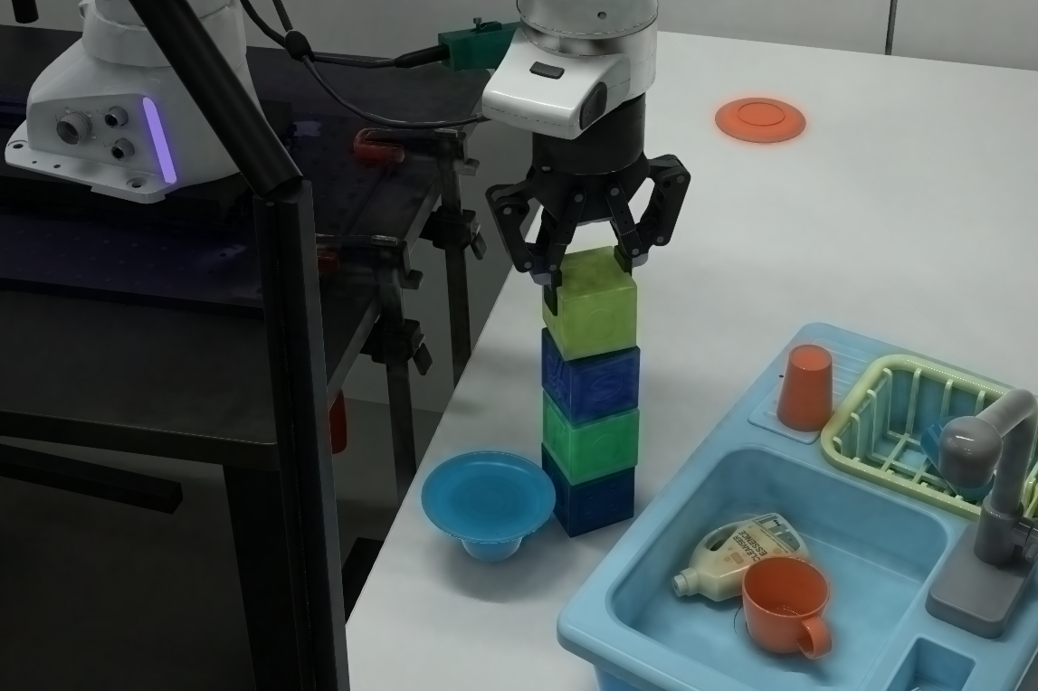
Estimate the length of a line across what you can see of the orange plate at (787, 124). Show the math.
True span ≈ 9.7 cm
Edges: (714, 120), (805, 120)
Span in the image = 805 - 714 = 91 px
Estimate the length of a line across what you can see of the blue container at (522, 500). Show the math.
True span ≈ 9.8 cm
Edges: (421, 496), (555, 496)
Span in the image = 555 - 421 = 134 px
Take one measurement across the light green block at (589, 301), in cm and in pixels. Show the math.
True span ≈ 7.4 cm
Edges: (579, 251), (600, 353)
Span in the image = sqrt((600 - 579)^2 + (353 - 251)^2) = 104 px
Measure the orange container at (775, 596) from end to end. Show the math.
True span ≈ 6.4 cm
Edges: (784, 556), (788, 652)
Span in the image = sqrt((788 - 784)^2 + (652 - 556)^2) = 96 px
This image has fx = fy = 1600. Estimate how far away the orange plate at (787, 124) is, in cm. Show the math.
Distance = focal length * true span / span in the image = 1600 * 9.7 / 91 = 170.5 cm
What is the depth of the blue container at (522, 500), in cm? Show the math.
Distance = focal length * true span / span in the image = 1600 * 9.8 / 134 = 117.0 cm
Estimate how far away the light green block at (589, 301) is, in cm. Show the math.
Distance = focal length * true span / span in the image = 1600 * 7.4 / 104 = 113.8 cm
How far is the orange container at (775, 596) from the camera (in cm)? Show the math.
Distance = focal length * true span / span in the image = 1600 * 6.4 / 96 = 106.7 cm
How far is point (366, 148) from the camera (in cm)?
141.9
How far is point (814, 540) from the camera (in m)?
1.15
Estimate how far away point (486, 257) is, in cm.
217.6
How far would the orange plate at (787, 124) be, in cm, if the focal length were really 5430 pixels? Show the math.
Distance = focal length * true span / span in the image = 5430 * 9.7 / 91 = 578.8 cm
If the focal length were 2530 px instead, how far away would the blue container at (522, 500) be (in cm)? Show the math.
Distance = focal length * true span / span in the image = 2530 * 9.8 / 134 = 185.0 cm
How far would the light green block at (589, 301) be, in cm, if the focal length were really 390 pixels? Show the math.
Distance = focal length * true span / span in the image = 390 * 7.4 / 104 = 27.8 cm
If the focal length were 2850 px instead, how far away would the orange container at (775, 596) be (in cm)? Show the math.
Distance = focal length * true span / span in the image = 2850 * 6.4 / 96 = 190.0 cm
